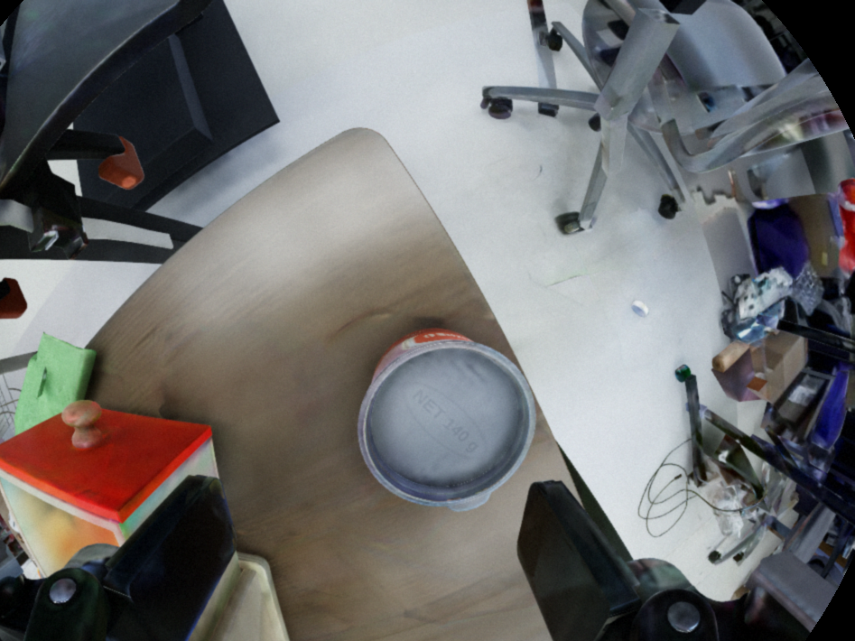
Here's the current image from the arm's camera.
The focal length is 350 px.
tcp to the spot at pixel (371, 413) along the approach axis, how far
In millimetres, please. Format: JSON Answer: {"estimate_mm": 55}
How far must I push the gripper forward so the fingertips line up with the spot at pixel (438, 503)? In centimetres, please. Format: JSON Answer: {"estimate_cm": 4.5}
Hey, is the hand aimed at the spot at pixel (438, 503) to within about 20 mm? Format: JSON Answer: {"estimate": false}
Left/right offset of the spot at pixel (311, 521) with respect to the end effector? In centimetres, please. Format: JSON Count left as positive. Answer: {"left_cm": 4.5}
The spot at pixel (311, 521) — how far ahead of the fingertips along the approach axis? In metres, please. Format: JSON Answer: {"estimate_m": 0.099}
